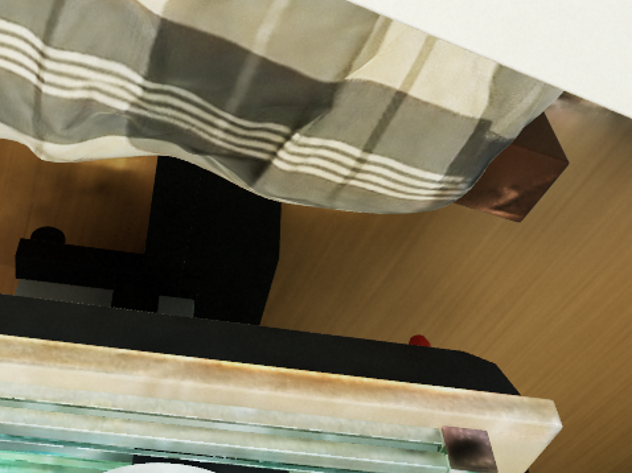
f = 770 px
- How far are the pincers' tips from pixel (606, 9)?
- 0.112 metres
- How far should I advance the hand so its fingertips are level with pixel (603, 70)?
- 0.077 metres
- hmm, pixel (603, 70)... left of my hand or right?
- Right
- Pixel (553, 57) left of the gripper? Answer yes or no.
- No
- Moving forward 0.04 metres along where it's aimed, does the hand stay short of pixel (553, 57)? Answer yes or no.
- Yes
